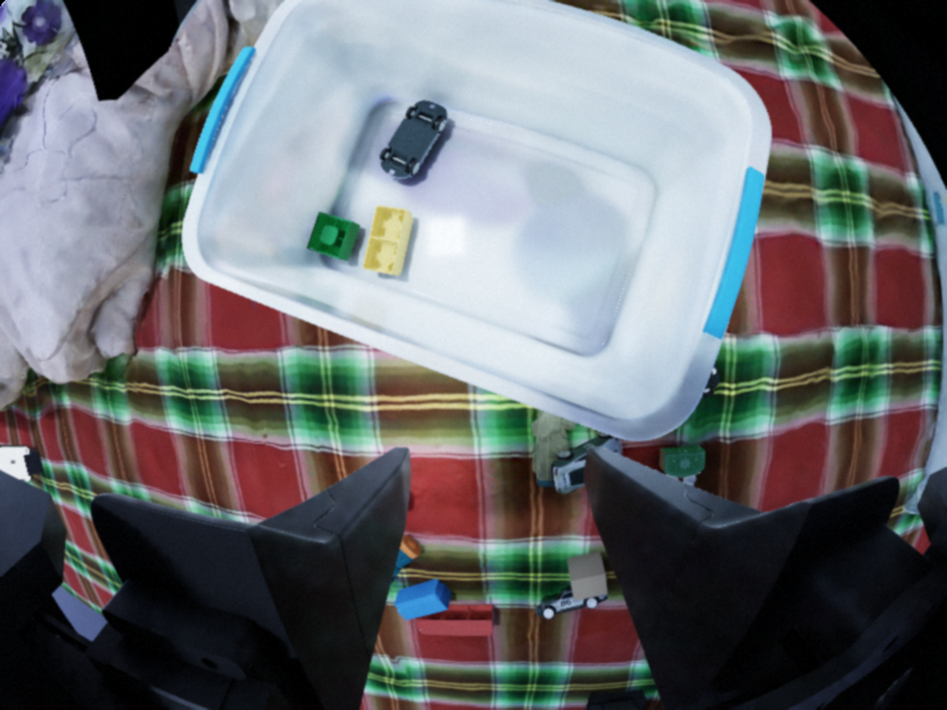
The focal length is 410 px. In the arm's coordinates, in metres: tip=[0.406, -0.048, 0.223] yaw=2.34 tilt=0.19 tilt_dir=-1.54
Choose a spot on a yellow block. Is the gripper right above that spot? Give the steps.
Yellow block: at (393, 250)
Spot straight below the gripper: (511, 370)
Offset right in the image ≈ -0.081 m
Offset up in the image ≈ 0.080 m
Image right, in the arm's axes = (cos(yaw), sin(yaw)) = (cos(2.34), sin(2.34)) = (-0.696, 0.718)
Image up, in the arm's axes = (-sin(yaw), cos(yaw)) = (-0.718, -0.696)
Move = offset right × image right + offset up × image up = -0.081 × (-0.696, 0.718) + 0.080 × (-0.718, -0.696) = (-0.001, -0.114) m
Target = tip + move = (0.406, -0.048) + (-0.001, -0.114) = (0.405, -0.162) m
Length of the move = √((-0.001)² + (-0.114)²) = 0.114 m
Lined up (within 0.02 m)? 0.114 ≥ 0.02, so no
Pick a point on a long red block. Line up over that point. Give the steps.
Long red block: at (480, 613)
Spot straight below the gripper: (511, 370)
Offset right in the image ≈ -0.016 m
Offset up in the image ≈ -0.225 m
Image right, in the arm's axes = (cos(yaw), sin(yaw)) = (cos(2.34), sin(2.34)) = (-0.696, 0.718)
Image up, in the arm's axes = (-sin(yaw), cos(yaw)) = (-0.718, -0.696)
Move = offset right × image right + offset up × image up = -0.016 × (-0.696, 0.718) + (-0.225) × (-0.718, -0.696) = (0.173, 0.145) m
Target = tip + move = (0.406, -0.048) + (0.173, 0.145) = (0.579, 0.097) m
Length of the move = √(0.173² + 0.145²) = 0.226 m
Lined up to begin with (within 0.02 m)? 0.226 ≥ 0.02, so no
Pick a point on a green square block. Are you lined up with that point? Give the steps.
Green square block: at (331, 232)
Spot straight below the gripper: (511, 370)
Offset right in the image ≈ -0.125 m
Offset up in the image ≈ 0.094 m
Image right, in the arm's axes = (cos(yaw), sin(yaw)) = (cos(2.34), sin(2.34)) = (-0.696, 0.718)
Image up, in the arm's axes = (-sin(yaw), cos(yaw)) = (-0.718, -0.696)
Move = offset right × image right + offset up × image up = -0.125 × (-0.696, 0.718) + 0.094 × (-0.718, -0.696) = (0.020, -0.155) m
Target = tip + move = (0.406, -0.048) + (0.020, -0.155) = (0.426, -0.203) m
Length of the move = √(0.020² + (-0.155)²) = 0.156 m
Lined up (within 0.02 m)? 0.156 ≥ 0.02, so no
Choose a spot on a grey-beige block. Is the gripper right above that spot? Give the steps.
Grey-beige block: at (586, 567)
Spot straight below the gripper: (511, 370)
Offset right in the image ≈ 0.065 m
Offset up in the image ≈ -0.147 m
Image right, in the arm's axes = (cos(yaw), sin(yaw)) = (cos(2.34), sin(2.34)) = (-0.696, 0.718)
Image up, in the arm's axes = (-sin(yaw), cos(yaw)) = (-0.718, -0.696)
Move = offset right × image right + offset up × image up = 0.065 × (-0.696, 0.718) + (-0.147) × (-0.718, -0.696) = (0.060, 0.149) m
Target = tip + move = (0.406, -0.048) + (0.060, 0.149) = (0.466, 0.101) m
Length of the move = √(0.060² + 0.149²) = 0.161 m
Lined up (within 0.02 m)? 0.161 ≥ 0.02, so no
